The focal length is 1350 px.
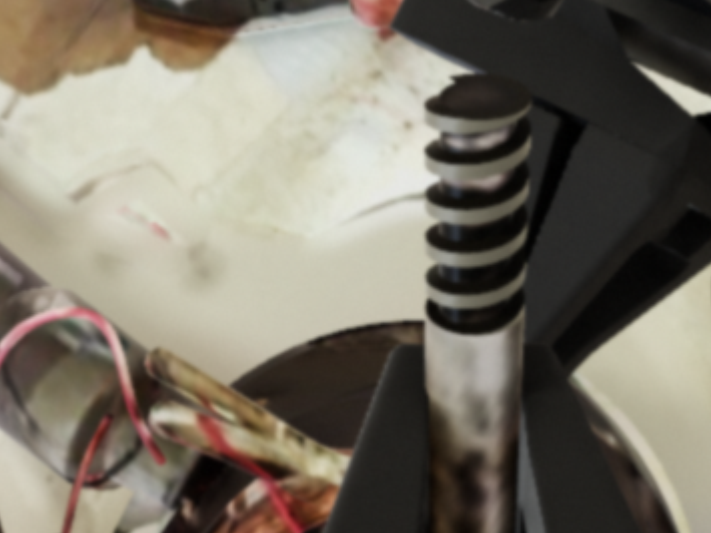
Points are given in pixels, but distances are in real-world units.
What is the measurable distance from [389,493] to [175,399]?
253 millimetres

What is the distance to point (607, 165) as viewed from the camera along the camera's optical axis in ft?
0.829

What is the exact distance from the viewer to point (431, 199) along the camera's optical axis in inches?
4.24

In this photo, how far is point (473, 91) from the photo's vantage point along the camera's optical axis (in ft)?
0.344

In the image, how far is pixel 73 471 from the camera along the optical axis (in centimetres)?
35.9

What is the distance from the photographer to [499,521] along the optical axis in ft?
0.405

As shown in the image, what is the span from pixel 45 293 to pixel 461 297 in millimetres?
285

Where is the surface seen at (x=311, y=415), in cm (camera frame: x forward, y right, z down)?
(34.6, -1.1, 3.8)

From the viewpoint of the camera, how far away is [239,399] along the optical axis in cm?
33.0

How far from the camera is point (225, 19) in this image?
0.469 meters

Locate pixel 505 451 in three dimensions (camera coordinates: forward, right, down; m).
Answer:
(0.119, 0.013, 0.016)

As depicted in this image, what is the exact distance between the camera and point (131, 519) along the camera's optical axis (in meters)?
0.354

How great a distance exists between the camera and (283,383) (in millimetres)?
366

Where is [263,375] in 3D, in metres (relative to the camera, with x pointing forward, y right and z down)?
(0.360, -0.024, 0.028)
